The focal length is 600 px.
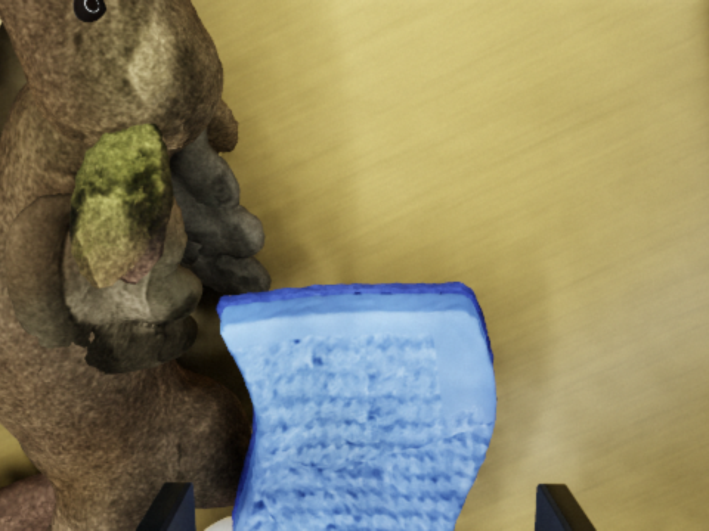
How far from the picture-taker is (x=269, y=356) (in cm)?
14.0

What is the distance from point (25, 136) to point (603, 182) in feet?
0.542

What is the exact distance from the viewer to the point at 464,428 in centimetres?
15.0

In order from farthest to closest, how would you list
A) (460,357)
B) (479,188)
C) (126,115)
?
(479,188) > (460,357) > (126,115)

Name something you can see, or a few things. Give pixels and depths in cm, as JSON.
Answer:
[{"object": "blue sponge", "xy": [380, 455], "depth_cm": 15.5}]

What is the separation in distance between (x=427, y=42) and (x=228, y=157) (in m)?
0.073

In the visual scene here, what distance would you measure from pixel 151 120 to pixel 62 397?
0.071 metres

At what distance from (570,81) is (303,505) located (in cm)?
15.0

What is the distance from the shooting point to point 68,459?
15.4 centimetres

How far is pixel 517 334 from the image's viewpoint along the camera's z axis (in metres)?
0.205

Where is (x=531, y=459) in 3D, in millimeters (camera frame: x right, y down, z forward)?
(62, 69, 213)

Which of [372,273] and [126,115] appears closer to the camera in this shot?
[126,115]

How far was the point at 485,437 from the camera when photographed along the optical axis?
5.91 inches

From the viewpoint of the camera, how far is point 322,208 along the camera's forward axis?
19.7 cm

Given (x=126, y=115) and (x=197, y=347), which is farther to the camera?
(x=197, y=347)

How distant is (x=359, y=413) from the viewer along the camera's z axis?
0.150 metres

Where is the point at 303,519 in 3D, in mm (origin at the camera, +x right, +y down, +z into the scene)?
(-14, 69, 163)

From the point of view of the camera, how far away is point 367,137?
0.634 feet
